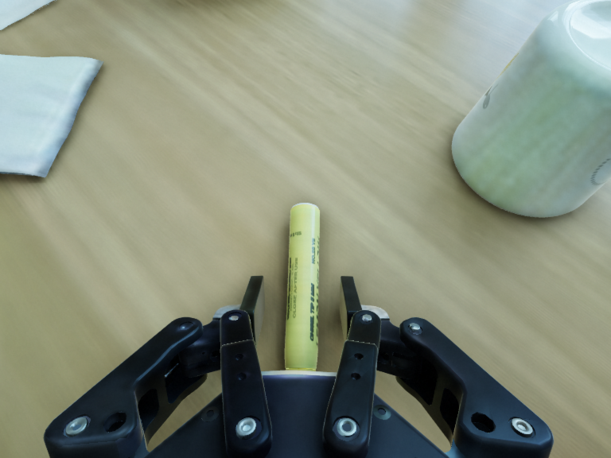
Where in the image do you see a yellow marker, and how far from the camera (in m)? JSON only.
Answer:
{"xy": [298, 295], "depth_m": 0.171}

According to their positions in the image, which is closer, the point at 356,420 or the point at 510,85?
the point at 356,420

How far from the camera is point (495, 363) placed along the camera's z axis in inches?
6.83

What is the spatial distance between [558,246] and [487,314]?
0.069 m

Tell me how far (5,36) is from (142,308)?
0.299 metres

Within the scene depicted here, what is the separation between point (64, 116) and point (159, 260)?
0.141m

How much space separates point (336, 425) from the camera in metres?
0.086

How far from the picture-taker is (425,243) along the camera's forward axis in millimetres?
204

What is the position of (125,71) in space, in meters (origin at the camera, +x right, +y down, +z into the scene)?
(-0.150, -0.132, 0.271)

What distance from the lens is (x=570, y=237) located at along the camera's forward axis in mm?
206

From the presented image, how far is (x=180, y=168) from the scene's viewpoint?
0.749 ft

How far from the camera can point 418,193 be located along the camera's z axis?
0.220 meters

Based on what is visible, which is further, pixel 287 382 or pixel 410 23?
pixel 410 23

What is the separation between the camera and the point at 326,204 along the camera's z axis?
21.6cm

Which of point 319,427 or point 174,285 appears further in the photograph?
point 174,285

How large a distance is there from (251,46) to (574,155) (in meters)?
0.251

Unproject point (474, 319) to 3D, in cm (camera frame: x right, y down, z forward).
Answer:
(9.5, 5.1, 18.4)

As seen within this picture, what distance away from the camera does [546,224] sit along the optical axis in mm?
209
